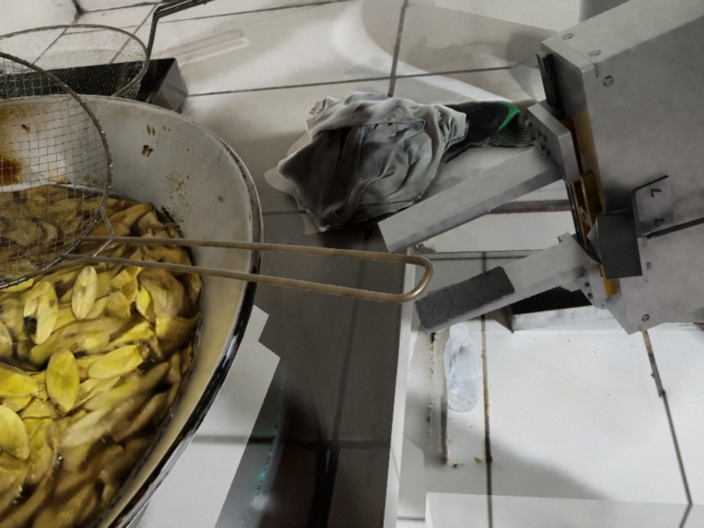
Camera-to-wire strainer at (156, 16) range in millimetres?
927
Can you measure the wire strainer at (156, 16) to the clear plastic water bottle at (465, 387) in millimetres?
789
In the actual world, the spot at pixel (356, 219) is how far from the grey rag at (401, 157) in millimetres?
106
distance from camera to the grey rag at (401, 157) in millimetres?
797
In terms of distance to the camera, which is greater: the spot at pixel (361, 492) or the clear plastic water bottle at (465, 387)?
clear plastic water bottle at (465, 387)
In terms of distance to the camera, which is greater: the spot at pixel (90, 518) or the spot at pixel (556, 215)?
spot at pixel (556, 215)
